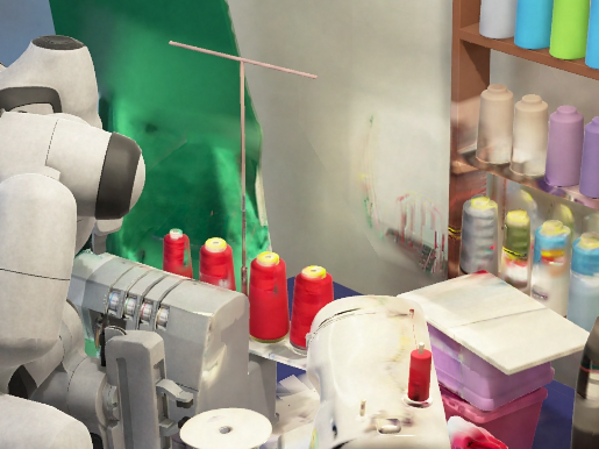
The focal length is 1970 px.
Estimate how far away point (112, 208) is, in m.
2.265
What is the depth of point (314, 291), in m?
2.737
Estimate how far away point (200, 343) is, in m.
2.660
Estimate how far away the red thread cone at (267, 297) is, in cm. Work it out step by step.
True span: about 13.4 cm
Edges: (266, 251), (269, 343)
Apparent span = sqrt((269 - 266)^2 + (343 - 251)^2) = 92 px
Depth = focal length * true span / apparent span = 1970 * 13.4 / 92 = 286.9 cm
